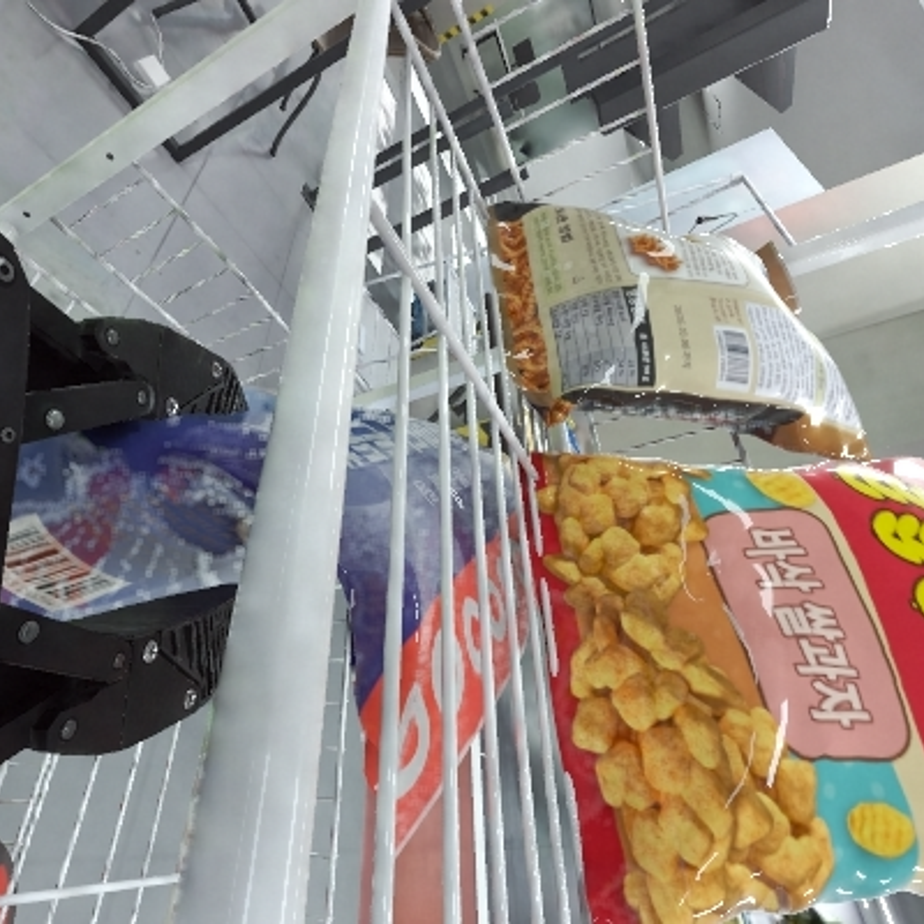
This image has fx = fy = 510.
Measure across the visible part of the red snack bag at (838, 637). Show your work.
Real span ≈ 14.3 cm
Edges: (838, 460), (838, 903)
Apparent span = 903 - 460 = 443 px
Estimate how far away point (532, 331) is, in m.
0.255
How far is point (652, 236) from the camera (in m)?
0.257
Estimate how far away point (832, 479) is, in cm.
19.6
